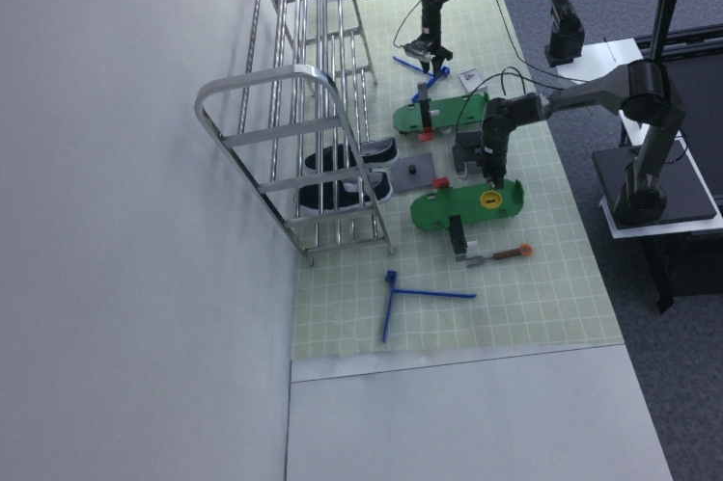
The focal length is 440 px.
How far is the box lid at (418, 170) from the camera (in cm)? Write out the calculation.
True size ≈ 12.2 cm
Endpoints: (391, 176), (434, 167)
Apparent size = √((434 − 391)² + (176 − 167)²) = 44 px
Depth = focal length × true size / apparent size = 440 × 12.2 / 44 = 122.0 cm
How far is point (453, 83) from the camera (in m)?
1.424
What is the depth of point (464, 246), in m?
0.956
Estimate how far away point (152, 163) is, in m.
0.644
